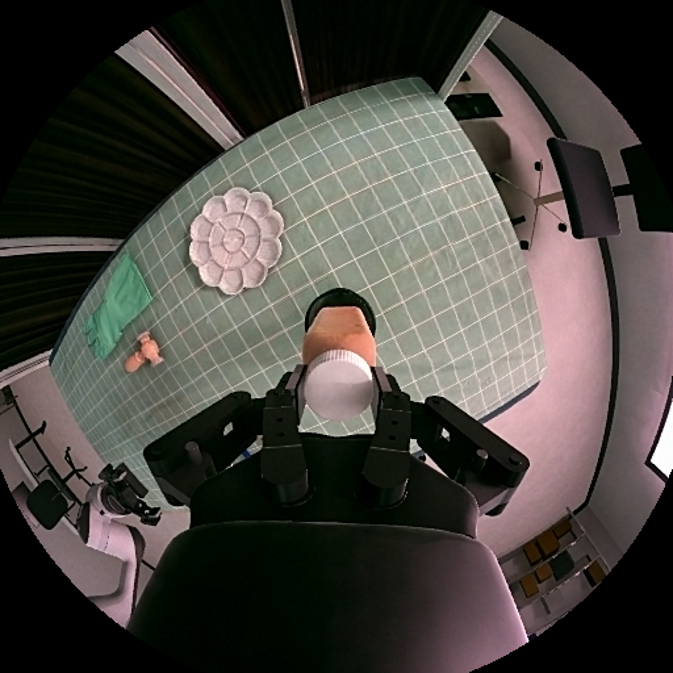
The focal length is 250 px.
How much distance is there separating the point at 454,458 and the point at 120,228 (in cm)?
98.6

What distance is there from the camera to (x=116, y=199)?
408 mm

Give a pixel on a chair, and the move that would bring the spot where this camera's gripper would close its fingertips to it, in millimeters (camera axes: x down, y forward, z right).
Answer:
(593,224), offset (-471, 372, 1010)

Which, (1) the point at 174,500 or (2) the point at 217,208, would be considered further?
(2) the point at 217,208

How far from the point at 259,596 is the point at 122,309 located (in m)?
0.60

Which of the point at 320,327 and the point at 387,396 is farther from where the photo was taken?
the point at 320,327

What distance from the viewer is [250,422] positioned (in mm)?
106

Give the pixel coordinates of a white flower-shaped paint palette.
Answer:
(239, 245)

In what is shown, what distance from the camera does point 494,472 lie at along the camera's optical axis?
0.06 metres

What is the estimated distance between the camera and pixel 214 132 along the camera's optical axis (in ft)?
1.28

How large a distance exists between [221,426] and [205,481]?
0.03 meters

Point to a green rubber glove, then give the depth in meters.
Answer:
(112,313), 0.395 meters

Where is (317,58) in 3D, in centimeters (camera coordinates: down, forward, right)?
(-84.4, 41.0, -5.8)

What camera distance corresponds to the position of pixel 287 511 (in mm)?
51

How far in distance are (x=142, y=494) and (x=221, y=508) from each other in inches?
23.63

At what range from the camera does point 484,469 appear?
2.69 inches

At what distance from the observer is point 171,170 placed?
0.45 metres

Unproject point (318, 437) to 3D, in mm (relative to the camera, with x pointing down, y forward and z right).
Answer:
(36, 85, -6)

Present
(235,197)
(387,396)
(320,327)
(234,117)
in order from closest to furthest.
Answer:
(387,396) < (320,327) < (235,197) < (234,117)

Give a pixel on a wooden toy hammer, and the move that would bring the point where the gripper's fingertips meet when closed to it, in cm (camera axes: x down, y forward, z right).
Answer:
[129,367], offset (3.8, 25.5, -45.2)

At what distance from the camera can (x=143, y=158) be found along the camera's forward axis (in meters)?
0.34
